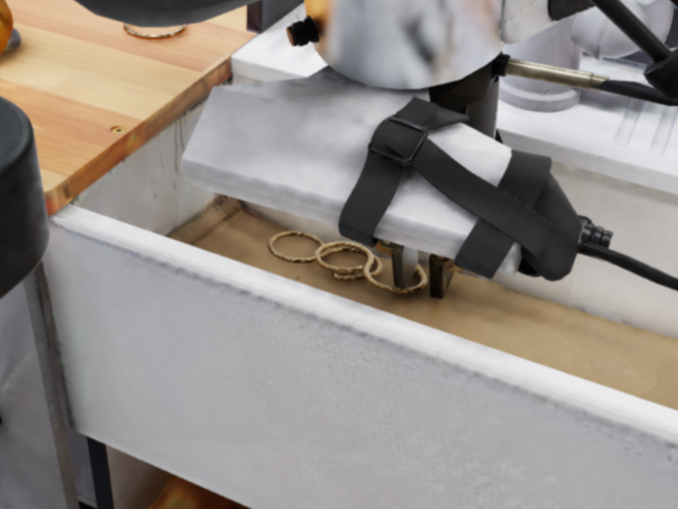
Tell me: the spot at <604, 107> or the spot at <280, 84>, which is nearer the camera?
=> The spot at <280, 84> is in front.
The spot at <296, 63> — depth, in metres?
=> Depth: 0.522 m.
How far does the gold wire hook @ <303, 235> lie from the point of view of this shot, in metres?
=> 0.572 m.
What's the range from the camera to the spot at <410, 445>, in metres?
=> Somewhere near 0.396 m.
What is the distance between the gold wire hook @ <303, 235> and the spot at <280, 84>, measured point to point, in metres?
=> roughly 0.215 m
